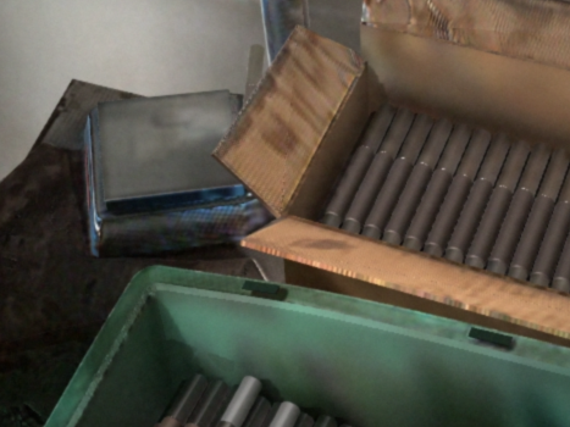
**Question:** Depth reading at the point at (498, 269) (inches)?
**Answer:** approx. 33 in

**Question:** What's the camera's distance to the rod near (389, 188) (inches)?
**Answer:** approx. 35 in

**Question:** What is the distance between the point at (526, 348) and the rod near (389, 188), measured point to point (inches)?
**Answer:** approx. 8 in

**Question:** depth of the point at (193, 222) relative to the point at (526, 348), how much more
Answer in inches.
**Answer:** approx. 10 in

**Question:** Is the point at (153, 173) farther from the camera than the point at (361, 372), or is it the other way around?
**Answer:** the point at (153, 173)

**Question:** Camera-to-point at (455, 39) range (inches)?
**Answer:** approx. 35 in

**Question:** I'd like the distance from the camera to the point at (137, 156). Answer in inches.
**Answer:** approx. 38 in

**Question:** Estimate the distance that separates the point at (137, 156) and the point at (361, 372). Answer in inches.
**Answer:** approx. 11 in

